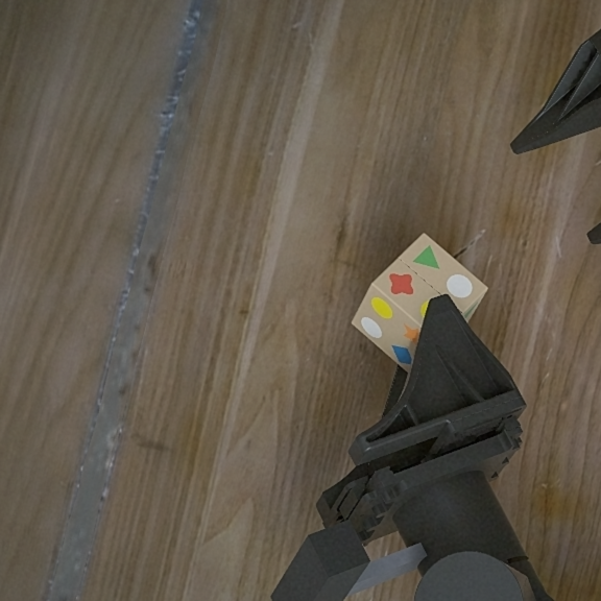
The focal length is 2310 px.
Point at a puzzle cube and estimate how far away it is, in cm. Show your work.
Position in the image: (391, 318)
Edges: (379, 348), (456, 260)
Span in the image = √((456 - 379)² + (348 - 260)²) = 117 px
True span ≈ 6.9 cm
Distance from the camera = focal length × true span / span in the image = 2310 × 6.9 / 117 = 136.2 cm
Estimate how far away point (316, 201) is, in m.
1.485
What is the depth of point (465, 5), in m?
1.492
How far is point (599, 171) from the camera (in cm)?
147.0
